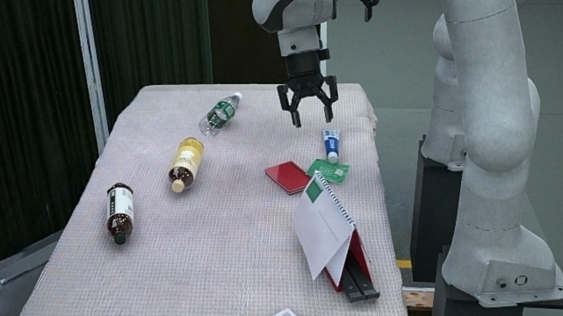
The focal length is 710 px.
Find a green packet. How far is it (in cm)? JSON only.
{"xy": [334, 170], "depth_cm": 172.5}
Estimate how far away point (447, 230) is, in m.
1.828
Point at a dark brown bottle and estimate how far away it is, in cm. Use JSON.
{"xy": [123, 197], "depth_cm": 156.4}
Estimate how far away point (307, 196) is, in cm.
144.3
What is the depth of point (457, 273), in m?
1.321
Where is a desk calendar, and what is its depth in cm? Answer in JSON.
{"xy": [334, 226], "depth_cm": 132.1}
